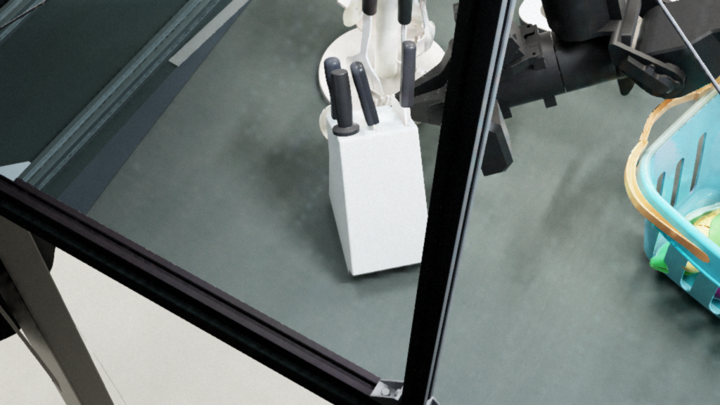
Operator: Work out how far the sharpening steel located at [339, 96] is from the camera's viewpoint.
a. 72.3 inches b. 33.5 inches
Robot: b
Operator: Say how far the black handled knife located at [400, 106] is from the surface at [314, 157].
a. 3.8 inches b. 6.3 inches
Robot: b
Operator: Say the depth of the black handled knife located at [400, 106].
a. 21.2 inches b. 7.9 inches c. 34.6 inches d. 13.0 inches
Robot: c
